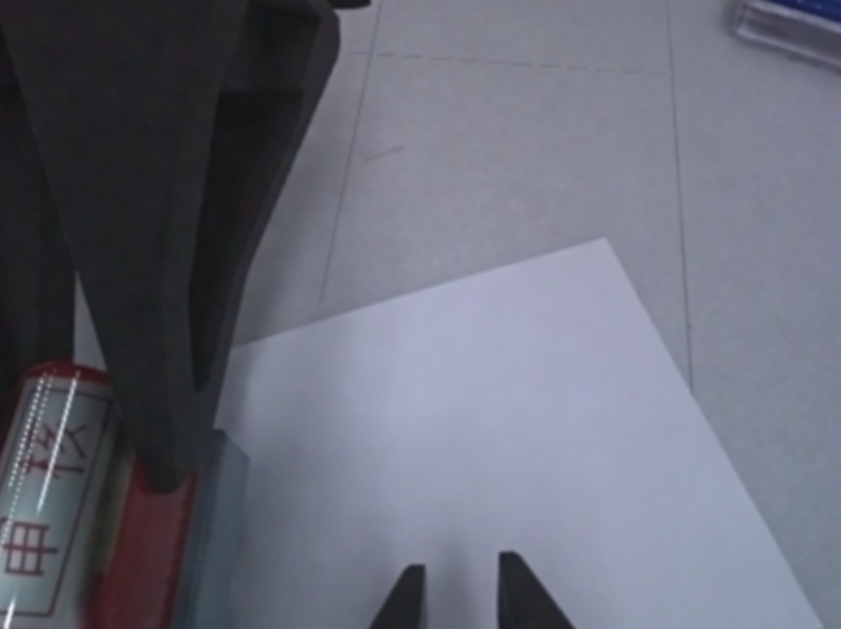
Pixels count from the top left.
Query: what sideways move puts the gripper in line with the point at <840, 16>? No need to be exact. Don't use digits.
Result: right: eleven centimetres
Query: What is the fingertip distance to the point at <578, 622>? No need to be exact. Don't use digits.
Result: four centimetres
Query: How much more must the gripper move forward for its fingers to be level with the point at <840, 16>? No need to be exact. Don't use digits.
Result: thirteen centimetres
